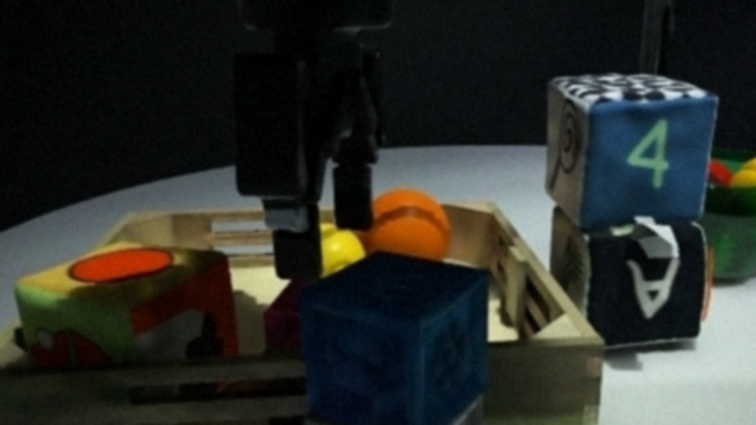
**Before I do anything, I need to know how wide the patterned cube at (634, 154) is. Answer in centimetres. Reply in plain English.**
Close to 10.1 cm.

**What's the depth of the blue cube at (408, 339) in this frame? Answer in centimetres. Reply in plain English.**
Roughly 25.4 cm from the viewpoint.

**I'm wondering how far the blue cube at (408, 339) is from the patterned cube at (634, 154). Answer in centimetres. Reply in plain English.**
Best guess: 22.4 cm.

